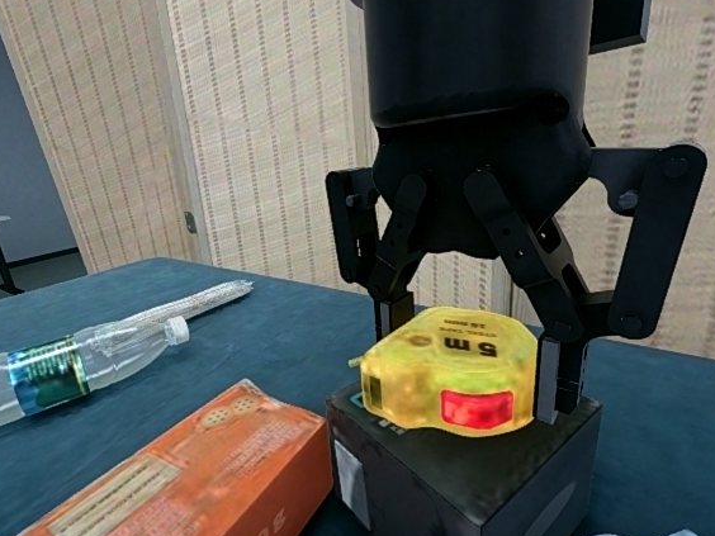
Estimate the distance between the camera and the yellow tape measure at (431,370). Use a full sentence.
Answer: The scene depth at the yellow tape measure at (431,370) is 0.156 meters.
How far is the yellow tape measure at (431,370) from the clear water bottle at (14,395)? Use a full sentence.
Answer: From the yellow tape measure at (431,370) to the clear water bottle at (14,395) it is 0.367 meters.
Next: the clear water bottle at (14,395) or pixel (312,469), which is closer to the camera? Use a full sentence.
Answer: For the clear water bottle at (14,395) versus pixel (312,469), closer to the camera is pixel (312,469).
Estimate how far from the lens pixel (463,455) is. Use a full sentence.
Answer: Measured from the camera, pixel (463,455) is 0.173 meters away.
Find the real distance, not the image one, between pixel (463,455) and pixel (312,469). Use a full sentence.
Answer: The distance from pixel (463,455) to pixel (312,469) is 0.094 meters.
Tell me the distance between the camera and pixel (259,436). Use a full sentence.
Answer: Relative to the camera, pixel (259,436) sits at a depth of 0.215 meters.
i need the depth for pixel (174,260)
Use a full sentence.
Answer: Pixel (174,260) appears at a camera distance of 0.869 meters.
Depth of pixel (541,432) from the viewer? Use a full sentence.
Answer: Relative to the camera, pixel (541,432) sits at a depth of 0.185 meters.
